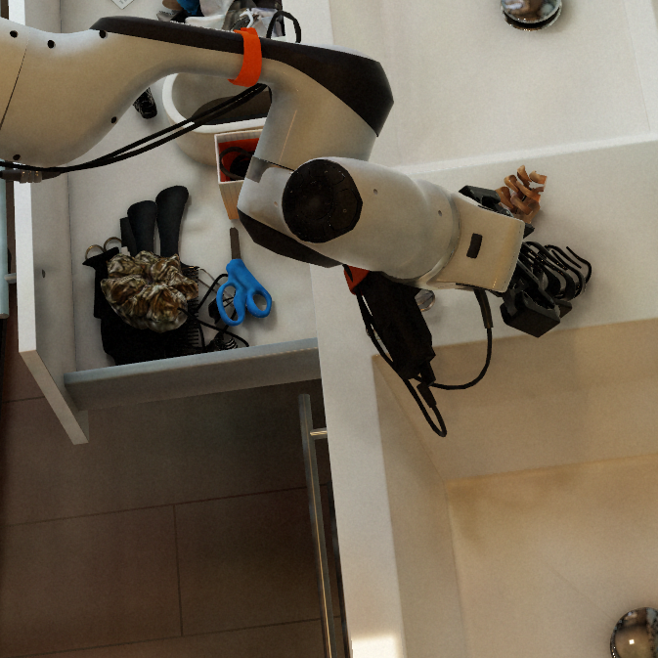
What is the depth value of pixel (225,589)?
8.7 ft
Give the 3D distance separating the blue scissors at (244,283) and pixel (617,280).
1.6 ft
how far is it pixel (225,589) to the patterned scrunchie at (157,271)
2.3 ft
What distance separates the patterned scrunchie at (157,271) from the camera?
6.9 ft
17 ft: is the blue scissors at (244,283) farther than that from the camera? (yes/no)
no
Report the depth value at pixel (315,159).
5.0 ft
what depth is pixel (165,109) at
7.1 ft
